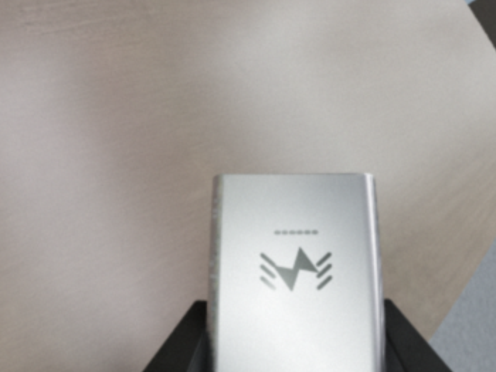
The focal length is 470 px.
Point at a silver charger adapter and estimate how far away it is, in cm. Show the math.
Pixel: (312, 290)
Endpoints: (207, 308), (383, 308)
Apparent size = 383 - 207 = 176 px
Physical size ~ 4.1 cm
Distance from the camera = focal length * physical size / apparent size = 470 * 4.1 / 176 = 10.9 cm
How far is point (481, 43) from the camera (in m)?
0.67
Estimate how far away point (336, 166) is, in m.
0.31
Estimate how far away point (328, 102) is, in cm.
33.8
